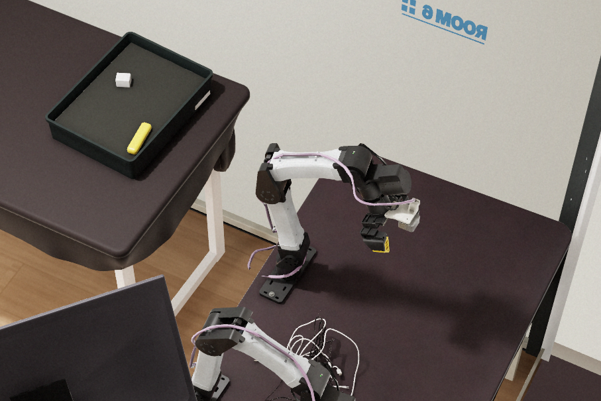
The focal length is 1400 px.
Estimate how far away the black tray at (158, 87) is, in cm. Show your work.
True size ≈ 32.0 cm
Edges: (91, 67), (170, 138)
Size in the image = sqrt((170 - 91)^2 + (138 - 67)^2) = 106 px
Distance from the camera = focal length * true size / size in the image = 1400 * 32.0 / 106 = 422.6 cm
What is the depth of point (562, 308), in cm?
422.4
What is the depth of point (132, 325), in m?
2.838
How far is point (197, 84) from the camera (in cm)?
404.7
